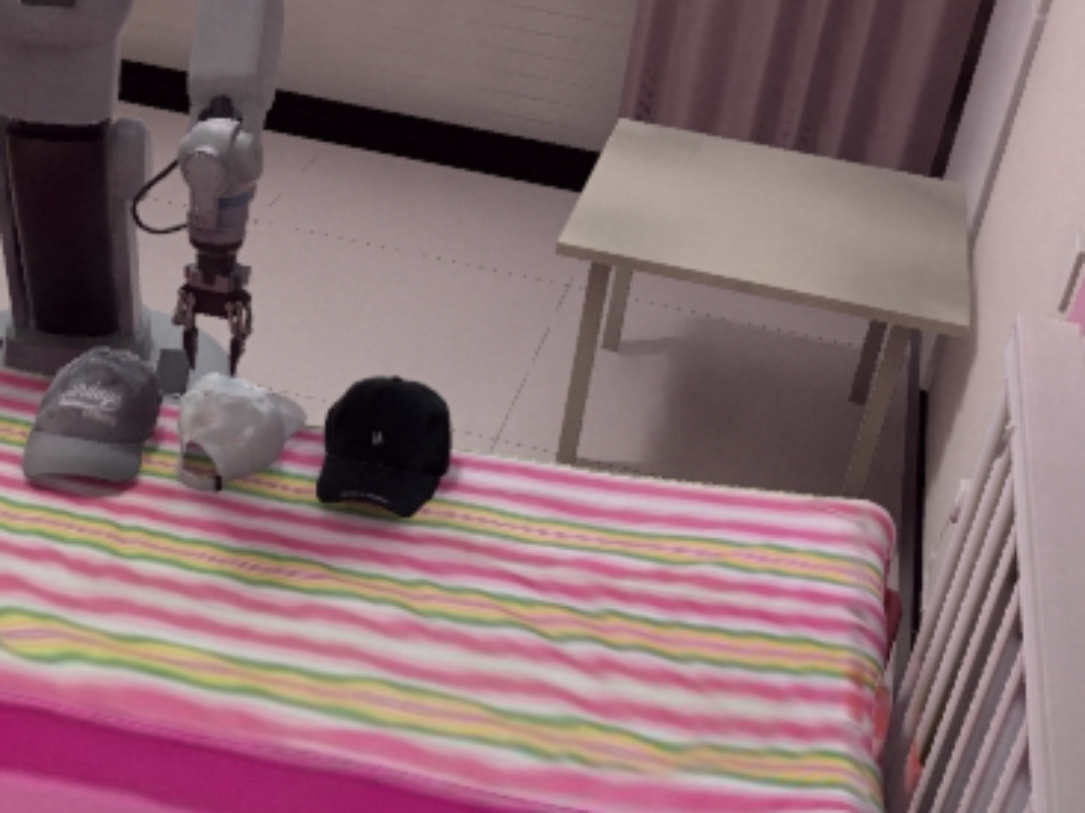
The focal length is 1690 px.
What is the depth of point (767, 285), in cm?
301.1
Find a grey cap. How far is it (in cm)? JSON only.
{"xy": [107, 430], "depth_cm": 225.8}
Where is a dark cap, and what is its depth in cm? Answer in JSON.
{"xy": [406, 439], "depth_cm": 223.5}
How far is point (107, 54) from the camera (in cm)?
249.5
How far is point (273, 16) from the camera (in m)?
2.09
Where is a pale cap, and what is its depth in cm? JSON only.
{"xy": [255, 433], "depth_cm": 225.4}
